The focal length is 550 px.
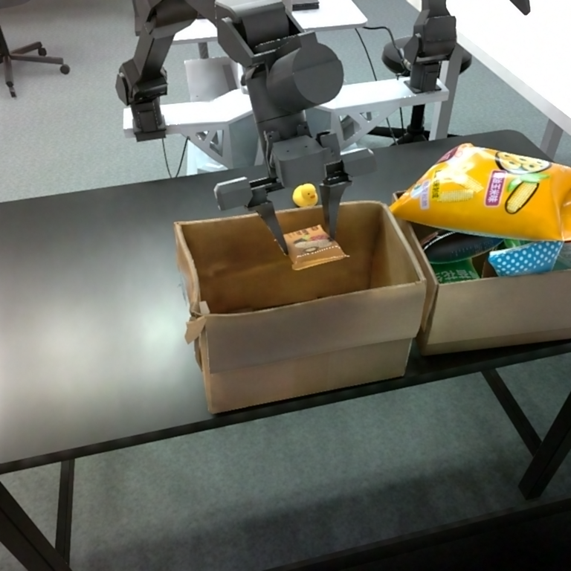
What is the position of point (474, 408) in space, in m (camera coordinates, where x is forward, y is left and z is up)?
(1.511, -0.522, -0.339)

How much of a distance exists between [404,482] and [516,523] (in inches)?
10.39

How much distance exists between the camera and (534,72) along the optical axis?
1297 mm

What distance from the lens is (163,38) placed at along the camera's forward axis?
33.16 inches

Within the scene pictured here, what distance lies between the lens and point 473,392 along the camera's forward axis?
1.550m

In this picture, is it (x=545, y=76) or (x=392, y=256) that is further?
(x=545, y=76)

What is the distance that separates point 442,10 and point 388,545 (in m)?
1.107

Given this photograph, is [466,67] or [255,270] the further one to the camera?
[466,67]

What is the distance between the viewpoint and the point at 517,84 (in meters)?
1.293

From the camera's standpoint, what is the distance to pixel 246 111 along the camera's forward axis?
4.123 ft

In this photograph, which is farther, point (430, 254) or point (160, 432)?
point (430, 254)

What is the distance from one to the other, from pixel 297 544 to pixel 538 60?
1297 mm

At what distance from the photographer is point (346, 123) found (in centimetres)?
140.0

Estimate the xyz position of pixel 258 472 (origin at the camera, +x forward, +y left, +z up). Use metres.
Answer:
(1.391, 0.069, -0.475)

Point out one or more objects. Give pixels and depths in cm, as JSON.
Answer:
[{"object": "blue snack bag", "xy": [539, 258], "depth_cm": 67.0}, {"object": "brown cardboard box", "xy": [280, 313], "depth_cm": 60.4}, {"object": "yellow toy duck", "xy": [308, 199], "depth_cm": 103.2}, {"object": "large chips bag", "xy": [457, 185], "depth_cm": 71.3}]

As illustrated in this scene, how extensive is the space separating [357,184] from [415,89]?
0.875ft

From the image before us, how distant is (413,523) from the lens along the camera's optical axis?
4.229 feet

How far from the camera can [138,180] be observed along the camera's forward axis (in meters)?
2.395
